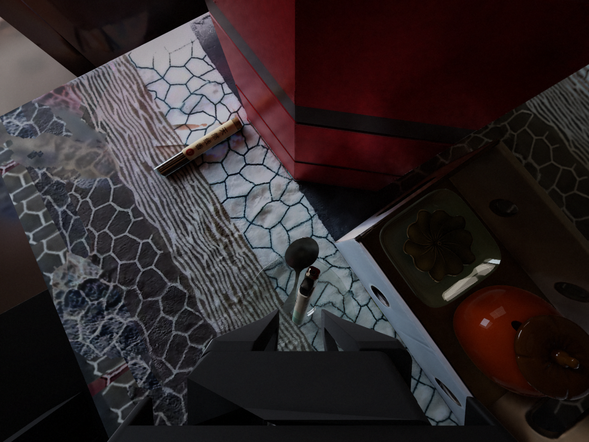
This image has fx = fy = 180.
> For the log: distance between the orange pot at (483,330) and the surface at (347,74) in cm? A rough figure will do. Return JSON.
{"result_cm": 25}
> For the log: distance between the flower incense holder at (449,247) and the metal spoon at (309,252) in cm? A rough figure will do. Return JSON.
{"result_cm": 18}
> For the log: distance between the incense tube at (192,150) and the brown ceramic lid at (564,347) in cm? A rough figure will do. Return JSON.
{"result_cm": 41}
> For the log: distance between the surface at (340,9) and the surface at (437,322) in cm? A rough figure will do. Return JSON.
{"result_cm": 29}
> For the log: distance between the surface at (49,395) and the surface at (276,357) in cm? A rough figure will do. Return JSON.
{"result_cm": 67}
> For the log: distance between the surface at (332,354) and the surface at (389,72) in cm? A rough figure will do. Return JSON.
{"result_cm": 12}
> Does the surface at (49,395) lie farther from the camera than the orange pot at (483,330)? Return JSON.
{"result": true}
